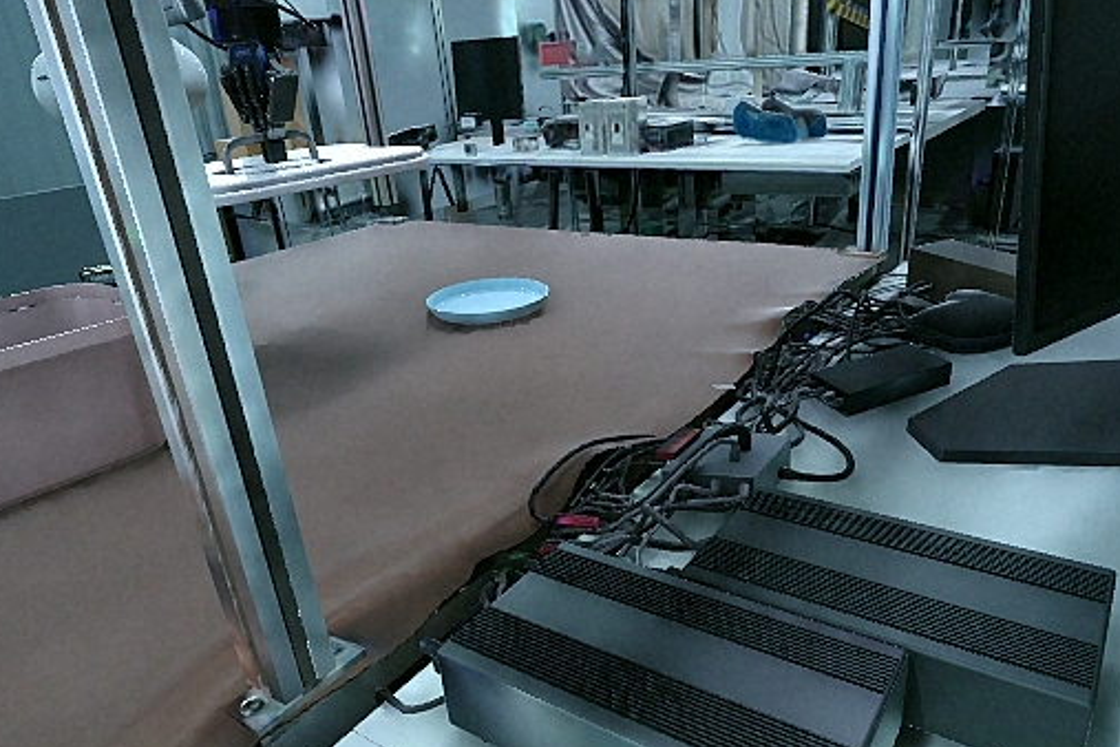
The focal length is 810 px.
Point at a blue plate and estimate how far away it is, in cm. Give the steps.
Pixel: (524, 292)
Endpoints: (428, 307), (547, 294)
Apparent size = √((547 - 428)² + (307 - 294)²) = 120 px
True size ≈ 18.1 cm
Depth = focal length × true size / apparent size = 810 × 18.1 / 120 = 122.2 cm
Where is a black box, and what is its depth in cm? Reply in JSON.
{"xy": [900, 367], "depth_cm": 87.0}
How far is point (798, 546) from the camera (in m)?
0.523
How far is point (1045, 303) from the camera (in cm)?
58.2
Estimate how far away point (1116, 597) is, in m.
0.548
